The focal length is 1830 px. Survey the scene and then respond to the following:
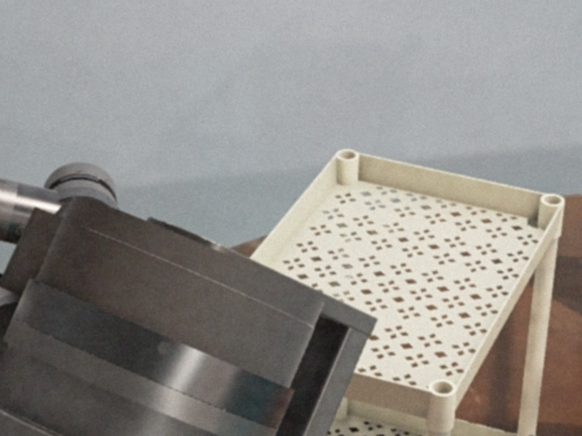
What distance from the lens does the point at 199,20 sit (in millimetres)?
2805

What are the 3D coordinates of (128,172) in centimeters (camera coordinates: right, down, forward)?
(-25.8, -7.2, 291.5)

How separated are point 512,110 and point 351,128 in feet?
0.896

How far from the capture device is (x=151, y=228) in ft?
1.904

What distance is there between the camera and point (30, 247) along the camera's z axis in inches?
25.44

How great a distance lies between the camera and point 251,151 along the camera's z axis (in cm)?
294.3

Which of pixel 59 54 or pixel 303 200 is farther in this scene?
pixel 59 54

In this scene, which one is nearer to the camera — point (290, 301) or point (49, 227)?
point (290, 301)

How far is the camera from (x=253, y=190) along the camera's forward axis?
2982 millimetres

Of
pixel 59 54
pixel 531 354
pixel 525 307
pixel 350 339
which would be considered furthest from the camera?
pixel 59 54

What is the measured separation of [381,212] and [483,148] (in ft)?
5.110

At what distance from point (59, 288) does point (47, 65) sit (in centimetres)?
223.2

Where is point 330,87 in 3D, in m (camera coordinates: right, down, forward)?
(0.064, -0.209, 2.914)

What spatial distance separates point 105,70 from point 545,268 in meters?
1.428

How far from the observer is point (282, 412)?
2.001ft

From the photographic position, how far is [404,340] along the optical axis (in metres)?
1.343

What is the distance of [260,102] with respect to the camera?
2901 mm
